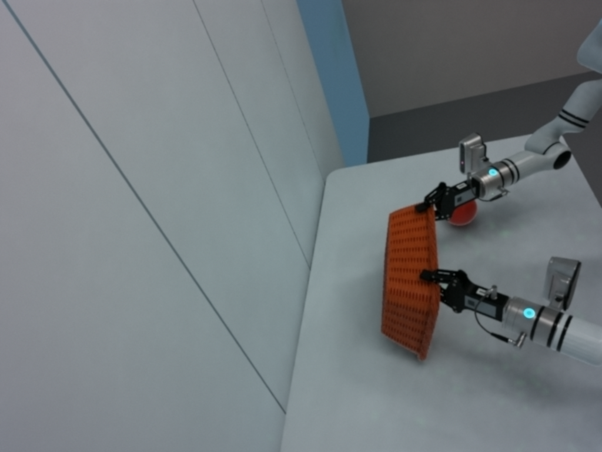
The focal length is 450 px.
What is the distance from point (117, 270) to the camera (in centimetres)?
50.2

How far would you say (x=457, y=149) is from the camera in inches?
54.27

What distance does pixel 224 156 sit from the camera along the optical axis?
2.644 feet

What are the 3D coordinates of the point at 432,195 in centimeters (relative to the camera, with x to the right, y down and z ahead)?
(27.4, -6.3, 92.7)

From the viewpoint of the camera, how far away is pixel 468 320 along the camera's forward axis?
3.044ft

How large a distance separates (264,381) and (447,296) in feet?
1.196

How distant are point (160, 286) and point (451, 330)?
61.9cm

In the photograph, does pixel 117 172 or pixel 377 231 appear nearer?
pixel 117 172

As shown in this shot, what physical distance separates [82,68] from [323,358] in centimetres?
72.2

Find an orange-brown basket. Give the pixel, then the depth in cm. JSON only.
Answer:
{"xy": [415, 326], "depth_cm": 81.8}

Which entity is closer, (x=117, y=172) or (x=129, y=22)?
(x=117, y=172)

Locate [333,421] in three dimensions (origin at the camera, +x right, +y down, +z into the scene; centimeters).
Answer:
(6.1, 37.5, 85.7)

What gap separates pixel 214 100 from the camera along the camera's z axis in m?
0.803

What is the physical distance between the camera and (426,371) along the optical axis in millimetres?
874

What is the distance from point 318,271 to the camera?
1172 millimetres

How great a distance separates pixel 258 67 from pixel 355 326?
2.102 ft

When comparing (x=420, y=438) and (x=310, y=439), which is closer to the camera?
(x=420, y=438)

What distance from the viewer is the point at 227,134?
0.832m
